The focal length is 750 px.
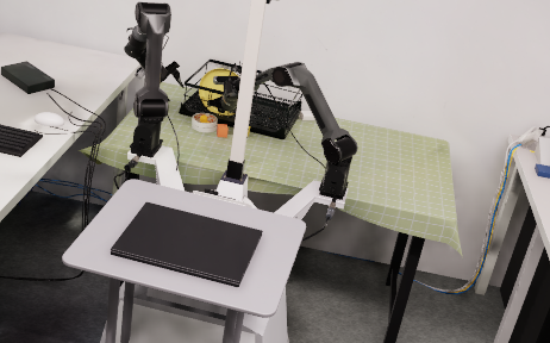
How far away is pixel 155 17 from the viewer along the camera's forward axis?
2.20m

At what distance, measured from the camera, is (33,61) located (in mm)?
2878

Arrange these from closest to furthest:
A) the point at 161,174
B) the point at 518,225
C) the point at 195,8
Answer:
the point at 161,174 < the point at 195,8 < the point at 518,225

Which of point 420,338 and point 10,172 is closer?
point 10,172

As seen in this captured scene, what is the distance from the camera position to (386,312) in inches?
119.51

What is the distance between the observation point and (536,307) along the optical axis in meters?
2.70

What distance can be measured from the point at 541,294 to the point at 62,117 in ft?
5.82

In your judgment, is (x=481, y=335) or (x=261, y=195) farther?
(x=261, y=195)

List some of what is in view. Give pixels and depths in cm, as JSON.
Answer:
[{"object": "laptop", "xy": [180, 245], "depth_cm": 183.9}, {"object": "black box", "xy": [16, 72], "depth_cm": 269.1}]

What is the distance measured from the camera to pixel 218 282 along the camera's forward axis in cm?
176.8

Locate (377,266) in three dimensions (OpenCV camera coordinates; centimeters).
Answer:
(45.3, 41.6, 330.9)

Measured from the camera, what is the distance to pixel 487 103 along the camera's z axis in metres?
2.92

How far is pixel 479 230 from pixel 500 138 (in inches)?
17.09

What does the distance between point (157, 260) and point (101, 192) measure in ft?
5.54

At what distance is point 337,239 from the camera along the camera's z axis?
10.877 feet

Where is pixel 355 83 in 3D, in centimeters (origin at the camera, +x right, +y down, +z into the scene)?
(31.8, -34.6, 296.5)

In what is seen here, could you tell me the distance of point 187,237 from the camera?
73.76 inches

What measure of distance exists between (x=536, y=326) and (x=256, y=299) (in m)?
1.37
